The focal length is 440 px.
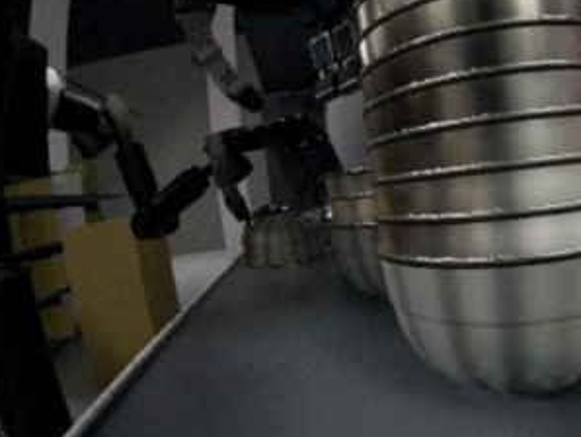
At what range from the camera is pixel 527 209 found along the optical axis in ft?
0.411

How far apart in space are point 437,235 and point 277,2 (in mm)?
351

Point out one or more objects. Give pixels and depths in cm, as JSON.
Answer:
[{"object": "steel bowl", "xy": [262, 250], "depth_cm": 66.7}]

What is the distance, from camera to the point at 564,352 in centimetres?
13.0

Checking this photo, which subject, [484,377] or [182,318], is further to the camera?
[182,318]

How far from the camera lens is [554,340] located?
13.0 cm

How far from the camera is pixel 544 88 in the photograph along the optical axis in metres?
0.120

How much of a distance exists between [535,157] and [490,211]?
0.024 meters

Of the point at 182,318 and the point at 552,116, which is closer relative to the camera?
the point at 552,116

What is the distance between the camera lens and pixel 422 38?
0.140 metres

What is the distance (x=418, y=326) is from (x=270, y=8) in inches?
14.45

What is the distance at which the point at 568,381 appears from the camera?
0.140 meters

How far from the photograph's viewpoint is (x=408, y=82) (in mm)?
151

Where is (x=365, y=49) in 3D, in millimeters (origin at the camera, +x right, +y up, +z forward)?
(30, 73, 177)

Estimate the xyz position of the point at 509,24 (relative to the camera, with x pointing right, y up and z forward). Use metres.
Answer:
(0.070, 0.065, 0.120)

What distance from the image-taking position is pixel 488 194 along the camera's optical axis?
0.133 meters

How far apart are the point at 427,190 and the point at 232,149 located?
648 millimetres
